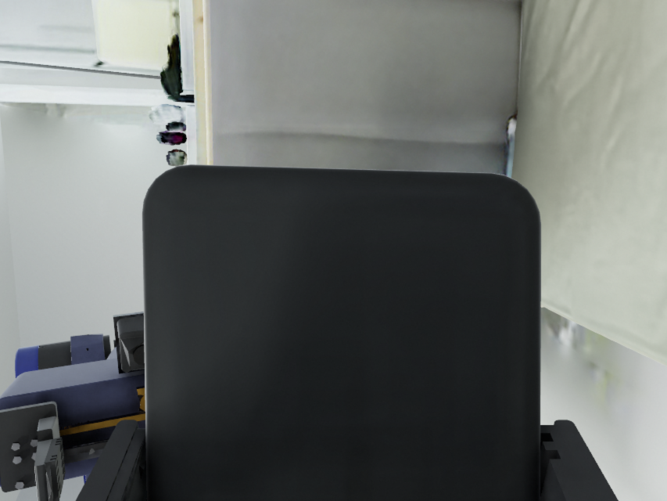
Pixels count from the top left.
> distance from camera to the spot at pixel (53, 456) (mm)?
238 mm
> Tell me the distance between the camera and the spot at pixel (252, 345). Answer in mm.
102 mm
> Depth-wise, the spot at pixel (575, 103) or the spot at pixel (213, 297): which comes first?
the spot at pixel (213, 297)
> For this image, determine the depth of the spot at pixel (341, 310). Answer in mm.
102 mm
